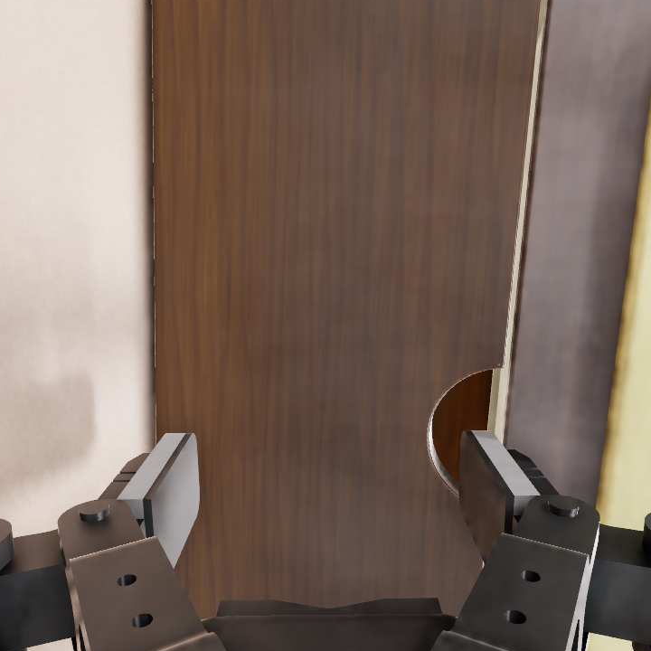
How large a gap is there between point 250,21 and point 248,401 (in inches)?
4.22

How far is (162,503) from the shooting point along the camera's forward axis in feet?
0.39

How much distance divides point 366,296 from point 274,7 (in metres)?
0.08

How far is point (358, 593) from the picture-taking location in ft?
0.59

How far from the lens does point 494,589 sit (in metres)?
0.07

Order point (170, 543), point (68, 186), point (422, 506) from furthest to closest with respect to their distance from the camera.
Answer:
point (422, 506)
point (68, 186)
point (170, 543)

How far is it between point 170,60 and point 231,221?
4.8cm

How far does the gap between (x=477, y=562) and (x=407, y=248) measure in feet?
0.30

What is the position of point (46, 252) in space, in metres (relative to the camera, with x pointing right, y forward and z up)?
(-0.066, 0.141, 0.017)

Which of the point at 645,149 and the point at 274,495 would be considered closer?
the point at 645,149

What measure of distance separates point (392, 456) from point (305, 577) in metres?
0.05

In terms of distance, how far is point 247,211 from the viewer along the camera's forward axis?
17.1 cm

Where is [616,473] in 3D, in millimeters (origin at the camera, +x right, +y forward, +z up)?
(75, 153, -38)

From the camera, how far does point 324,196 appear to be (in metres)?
0.16

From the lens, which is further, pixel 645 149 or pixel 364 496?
pixel 364 496

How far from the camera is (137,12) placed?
168 millimetres

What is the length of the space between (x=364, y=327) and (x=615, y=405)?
6.8 centimetres

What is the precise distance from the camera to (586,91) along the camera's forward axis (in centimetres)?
14.3

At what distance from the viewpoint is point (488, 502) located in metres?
0.12

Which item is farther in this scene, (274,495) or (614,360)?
(274,495)

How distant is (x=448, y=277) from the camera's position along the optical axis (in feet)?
0.52

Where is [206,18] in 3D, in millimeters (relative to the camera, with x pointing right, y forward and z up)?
(-33, 165, 85)

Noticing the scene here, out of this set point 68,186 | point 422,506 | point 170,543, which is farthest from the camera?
point 422,506
